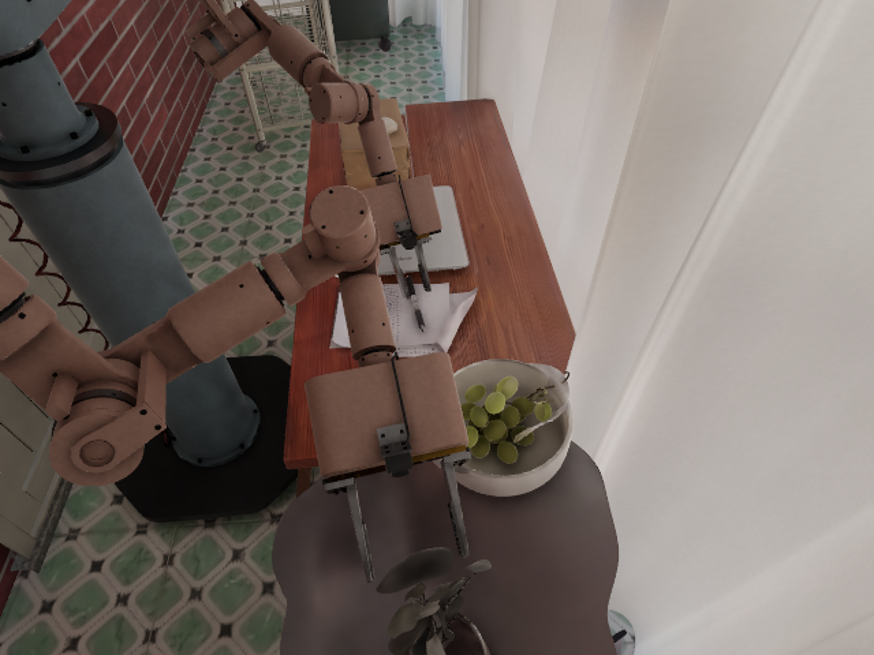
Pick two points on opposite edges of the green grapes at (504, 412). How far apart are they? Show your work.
True size: about 9.5 cm
Endpoints: (476, 384), (533, 440)
Size in pixels = sqrt((533 - 476)^2 + (440 - 384)^2) = 80 px
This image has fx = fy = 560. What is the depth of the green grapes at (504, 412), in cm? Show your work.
Depth = focal length * true size / size in pixels = 560 * 9.5 / 80 = 66.5 cm
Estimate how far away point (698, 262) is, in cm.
41.8
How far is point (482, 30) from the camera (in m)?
1.421
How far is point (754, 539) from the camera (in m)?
0.595
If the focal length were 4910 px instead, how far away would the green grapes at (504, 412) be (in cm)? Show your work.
Depth = focal length * true size / size in pixels = 4910 * 9.5 / 80 = 583.1 cm
